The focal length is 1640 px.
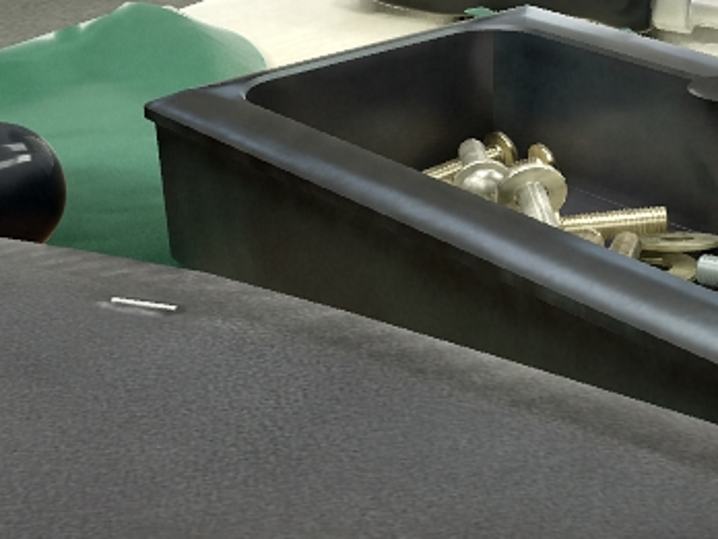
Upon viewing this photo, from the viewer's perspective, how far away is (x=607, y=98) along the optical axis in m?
0.359

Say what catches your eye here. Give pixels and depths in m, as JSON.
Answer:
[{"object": "gold washer", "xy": [671, 242], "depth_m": 0.331}]

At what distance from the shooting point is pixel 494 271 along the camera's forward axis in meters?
0.263

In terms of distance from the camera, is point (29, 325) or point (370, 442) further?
point (29, 325)

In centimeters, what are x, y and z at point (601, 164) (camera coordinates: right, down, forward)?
(5.4, -2.3, 36.5)

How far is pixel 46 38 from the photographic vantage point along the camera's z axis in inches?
19.05

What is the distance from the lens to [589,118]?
1.197 feet

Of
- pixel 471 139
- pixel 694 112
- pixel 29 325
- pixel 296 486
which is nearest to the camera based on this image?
pixel 296 486

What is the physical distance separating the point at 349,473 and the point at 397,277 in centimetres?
12.0

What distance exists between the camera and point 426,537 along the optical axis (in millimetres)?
159

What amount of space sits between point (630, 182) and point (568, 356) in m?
0.111

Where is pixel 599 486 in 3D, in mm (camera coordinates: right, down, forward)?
(24, 22, 168)

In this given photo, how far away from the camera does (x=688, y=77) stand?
0.339 metres

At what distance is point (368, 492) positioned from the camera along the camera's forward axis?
6.58 inches

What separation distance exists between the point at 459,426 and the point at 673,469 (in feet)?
0.077

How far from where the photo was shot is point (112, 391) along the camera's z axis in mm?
188
